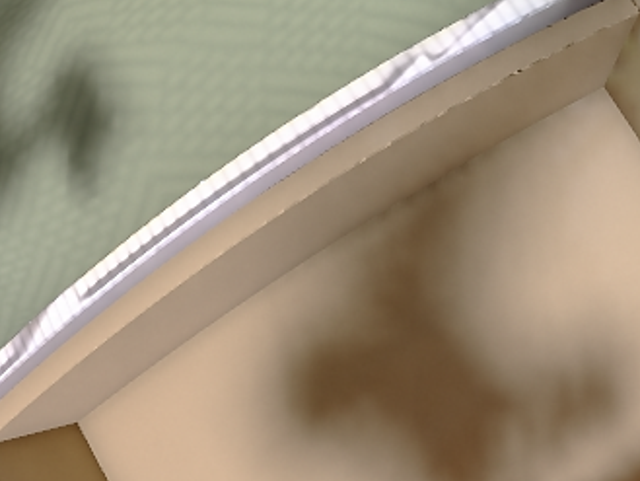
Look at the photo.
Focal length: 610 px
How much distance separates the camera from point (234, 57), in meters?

approx. 0.351 m

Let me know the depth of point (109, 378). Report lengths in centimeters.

approx. 34.2 cm

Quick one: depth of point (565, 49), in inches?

approx. 9.5 in

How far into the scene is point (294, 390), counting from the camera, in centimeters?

approx. 34.8 cm

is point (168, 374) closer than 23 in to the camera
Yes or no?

yes

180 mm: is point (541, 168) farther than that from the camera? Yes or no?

yes

